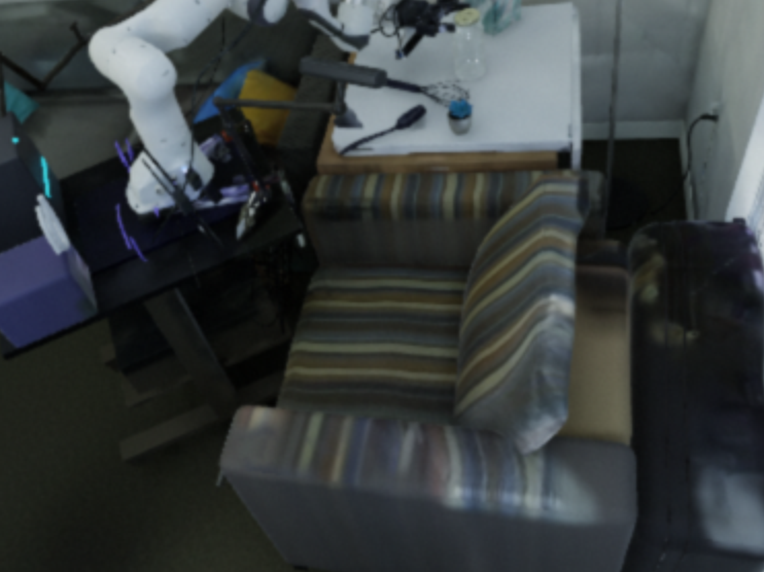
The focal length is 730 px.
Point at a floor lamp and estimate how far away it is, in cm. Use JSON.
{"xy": [627, 192], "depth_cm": 246.0}
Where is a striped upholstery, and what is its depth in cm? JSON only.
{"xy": [499, 375], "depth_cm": 141.8}
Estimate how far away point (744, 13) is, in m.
1.768
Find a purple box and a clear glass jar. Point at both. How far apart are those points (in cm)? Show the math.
Purple box: pixel (27, 282), depth ≈ 154.5 cm
Clear glass jar: pixel (474, 44), depth ≈ 188.8 cm
Difference in the image plane ≈ 120.4 cm
Depth difference = 188.8 - 154.5 = 34.3 cm
Total distance = √(difference in the image plane² + depth difference²) = √(120.4² + 34.3²) = 125.2 cm
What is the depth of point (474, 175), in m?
1.815
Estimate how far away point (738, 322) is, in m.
1.568
